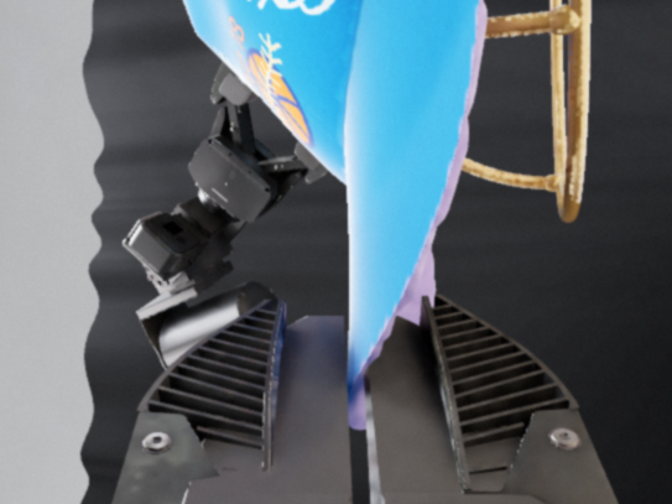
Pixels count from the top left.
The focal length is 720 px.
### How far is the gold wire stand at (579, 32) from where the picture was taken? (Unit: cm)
15.8 centimetres

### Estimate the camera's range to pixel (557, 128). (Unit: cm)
28.4 centimetres

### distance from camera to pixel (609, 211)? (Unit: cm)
168.7 centimetres

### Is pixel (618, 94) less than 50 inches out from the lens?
no

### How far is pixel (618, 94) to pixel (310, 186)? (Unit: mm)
797 millimetres

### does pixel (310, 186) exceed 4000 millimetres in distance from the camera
no

